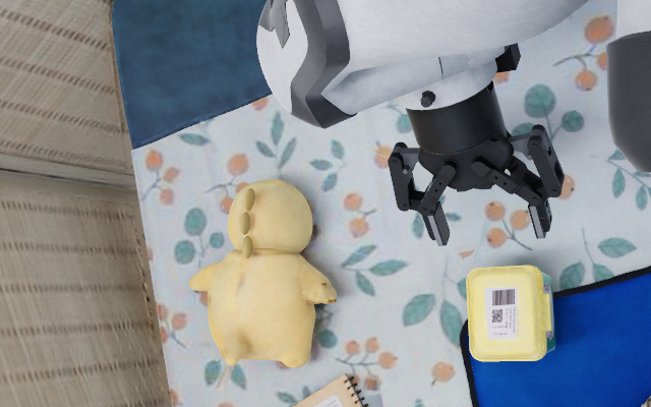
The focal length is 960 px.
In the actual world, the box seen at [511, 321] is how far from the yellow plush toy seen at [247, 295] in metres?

0.274 metres

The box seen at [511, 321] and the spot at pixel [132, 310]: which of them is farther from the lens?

the spot at pixel [132, 310]

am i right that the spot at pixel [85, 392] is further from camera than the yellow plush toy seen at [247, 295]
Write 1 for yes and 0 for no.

1

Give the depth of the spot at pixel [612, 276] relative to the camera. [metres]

0.926 metres

